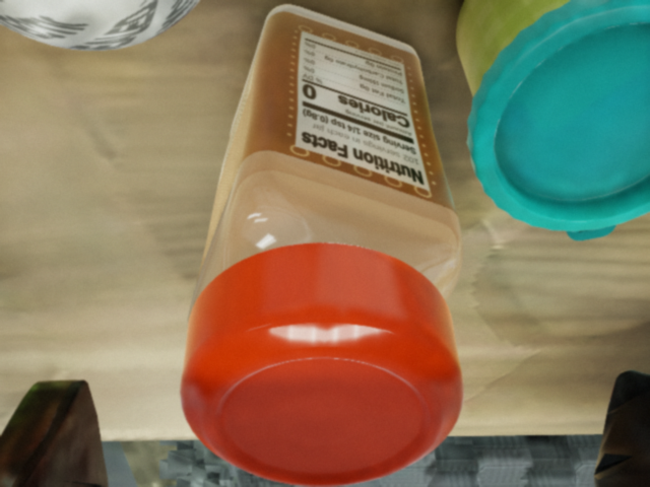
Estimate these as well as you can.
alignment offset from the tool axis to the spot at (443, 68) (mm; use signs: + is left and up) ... (-29, 27)
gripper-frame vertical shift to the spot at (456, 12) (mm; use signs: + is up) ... 42
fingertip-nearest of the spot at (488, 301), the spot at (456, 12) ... spot at (456, 12)
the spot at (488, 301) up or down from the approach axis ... down
